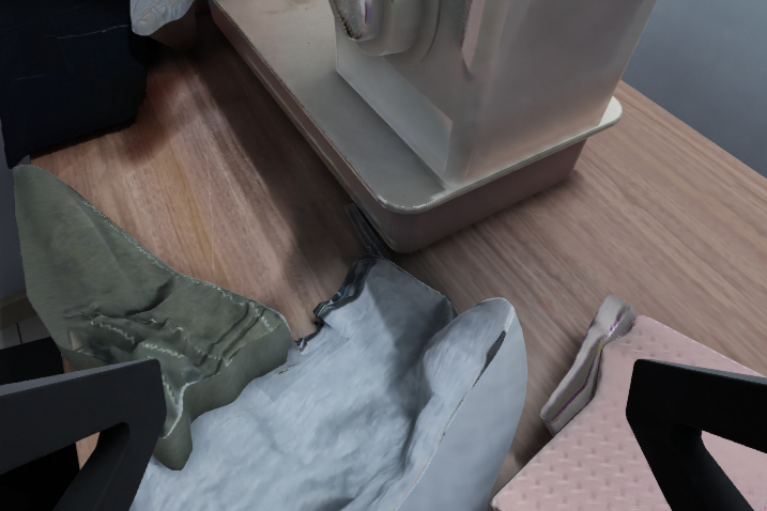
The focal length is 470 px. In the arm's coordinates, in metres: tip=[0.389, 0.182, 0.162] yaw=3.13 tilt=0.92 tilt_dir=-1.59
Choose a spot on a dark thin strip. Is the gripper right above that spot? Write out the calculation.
Dark thin strip: pixel (362, 225)
Where the gripper would land: (385, 487)
Offset right in the picture ≈ -0.012 m
Offset up in the picture ≈ 0.164 m
Picture right, in the arm's axes = (cos(yaw), sin(yaw)) = (cos(3.13), sin(3.13)) = (-1.000, 0.012)
Picture up, in the arm's axes = (-sin(yaw), cos(yaw)) = (-0.012, -1.000)
Move = offset right * picture right + offset up * picture up = -0.012 * (-1.000, 0.012) + 0.164 * (-0.012, -1.000) = (0.010, -0.164) m
New position = tip + move = (0.389, 0.182) + (0.010, -0.164) = (0.399, 0.018) m
Length of the move = sqrt(0.010^2 + (-0.164)^2) = 0.164 m
Lined up (within 0.02 m)? 0.164 >= 0.02, so no
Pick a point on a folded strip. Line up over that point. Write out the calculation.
Folded strip: pixel (558, 405)
Where the gripper would land: (385, 487)
Offset right in the picture ≈ 0.076 m
Offset up in the picture ≈ 0.033 m
Picture right, in the arm's axes = (cos(yaw), sin(yaw)) = (cos(3.13), sin(3.13)) = (-1.000, 0.012)
Picture up, in the arm's axes = (-sin(yaw), cos(yaw)) = (-0.012, -1.000)
Move = offset right * picture right + offset up * picture up = 0.076 * (-1.000, 0.012) + 0.033 * (-0.012, -1.000) = (-0.076, -0.032) m
New position = tip + move = (0.389, 0.182) + (-0.076, -0.032) = (0.313, 0.150) m
Length of the move = sqrt((-0.076)^2 + (-0.032)^2) = 0.082 m
Lined up already (within 0.02 m)? 0.082 >= 0.02, so no
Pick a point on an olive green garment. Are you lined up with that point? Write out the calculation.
Olive green garment: pixel (90, 261)
Where the gripper would land: (385, 487)
Offset right in the picture ≈ -0.167 m
Offset up in the picture ≈ 0.123 m
Picture right, in the arm's axes = (cos(yaw), sin(yaw)) = (cos(3.13), sin(3.13)) = (-1.000, 0.012)
Picture up, in the arm's axes = (-sin(yaw), cos(yaw)) = (-0.012, -1.000)
Move = offset right * picture right + offset up * picture up = -0.167 * (-1.000, 0.012) + 0.123 * (-0.012, -1.000) = (0.166, -0.125) m
New position = tip + move = (0.389, 0.182) + (0.166, -0.125) = (0.555, 0.057) m
Length of the move = sqrt(0.166^2 + (-0.125)^2) = 0.208 m
Lined up (within 0.02 m)? 0.208 >= 0.02, so no
